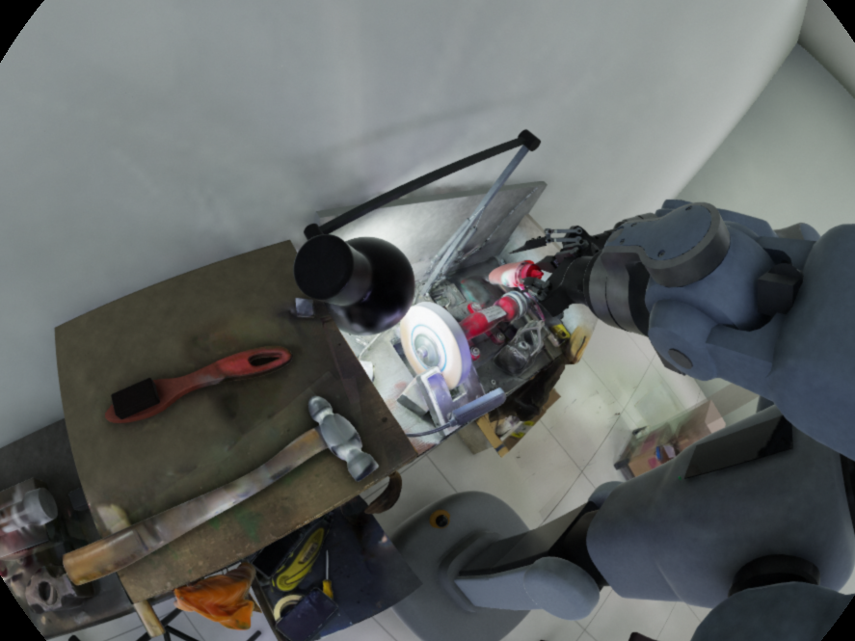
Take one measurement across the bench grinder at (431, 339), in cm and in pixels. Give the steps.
Actual size ≈ 13.8 cm
Endpoints: (414, 304), (455, 386)
Size in the image = √((455 - 414)² + (386 - 304)²) = 92 px
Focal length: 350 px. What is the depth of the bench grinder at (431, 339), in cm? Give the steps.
Distance from the camera = focal length · actual size / size in the image = 350 · 13.8 / 92 = 52.5 cm
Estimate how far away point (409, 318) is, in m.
0.544
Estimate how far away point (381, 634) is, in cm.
88.5
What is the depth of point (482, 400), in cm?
43.5
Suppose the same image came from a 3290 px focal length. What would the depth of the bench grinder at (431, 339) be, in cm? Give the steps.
Distance from the camera = focal length · actual size / size in the image = 3290 · 13.8 / 92 = 493.5 cm
